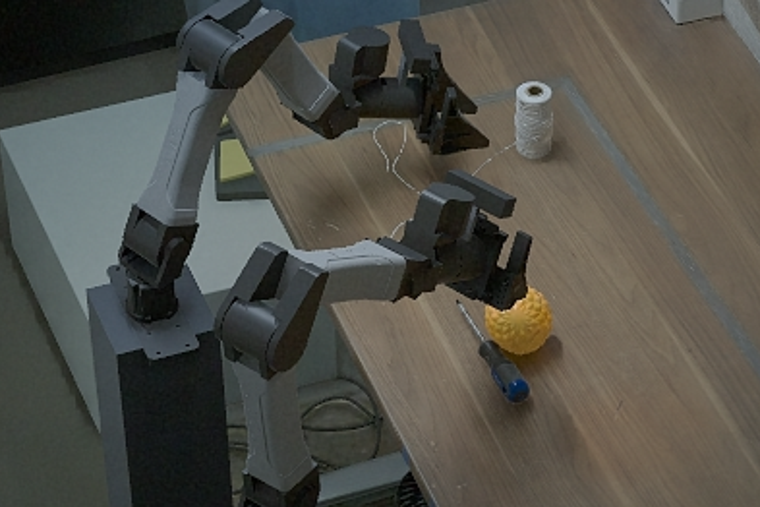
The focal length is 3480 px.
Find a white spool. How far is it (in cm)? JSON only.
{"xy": [538, 115], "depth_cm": 472.3}
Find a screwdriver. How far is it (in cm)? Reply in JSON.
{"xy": [509, 384], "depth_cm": 438.1}
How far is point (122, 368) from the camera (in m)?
4.503
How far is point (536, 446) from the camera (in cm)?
434.1
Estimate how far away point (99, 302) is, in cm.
456.2
